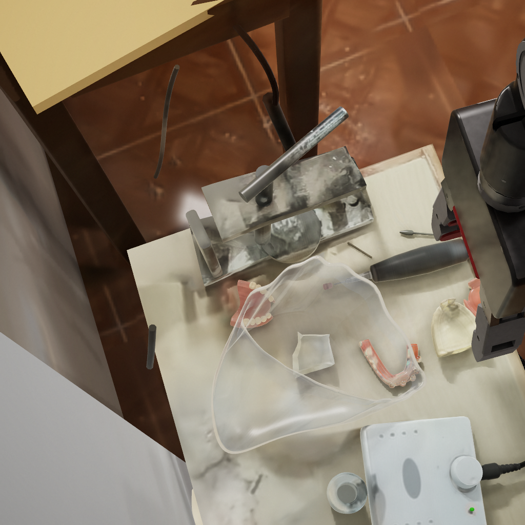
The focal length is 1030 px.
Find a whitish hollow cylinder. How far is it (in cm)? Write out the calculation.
Pixel: (349, 496)
Edge pixels: (326, 492), (367, 492)
Size in pixels = 367 - 326 = 41 px
Actual size: about 4.0 cm
Distance = focal length * actual size / size in pixels = 1030 * 4.0 / 41 = 100.5 cm
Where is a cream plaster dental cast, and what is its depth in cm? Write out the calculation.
Pixel: (451, 329)
Edge pixels: (448, 297), (457, 352)
Size in pixels = sqrt((457 - 448)^2 + (352 - 297)^2) = 56 px
Actual size: about 6.1 cm
Distance = focal length * actual size / size in pixels = 1030 * 6.1 / 56 = 112.2 cm
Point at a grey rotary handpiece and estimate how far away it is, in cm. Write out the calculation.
Pixel: (436, 259)
Edge pixels: (409, 250), (416, 275)
Size in pixels = sqrt((416 - 409)^2 + (275 - 250)^2) = 26 px
Actual size: about 2.9 cm
Distance = focal length * actual size / size in pixels = 1030 * 2.9 / 26 = 114.9 cm
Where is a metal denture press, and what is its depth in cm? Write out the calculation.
Pixel: (291, 192)
Edge pixels: (195, 252), (356, 164)
Size in pixels = sqrt((356 - 195)^2 + (252 - 164)^2) = 183 px
Actual size: about 20.1 cm
Distance = focal length * actual size / size in pixels = 1030 * 20.1 / 183 = 113.1 cm
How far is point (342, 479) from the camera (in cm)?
101.6
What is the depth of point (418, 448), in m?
1.026
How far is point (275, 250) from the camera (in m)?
1.150
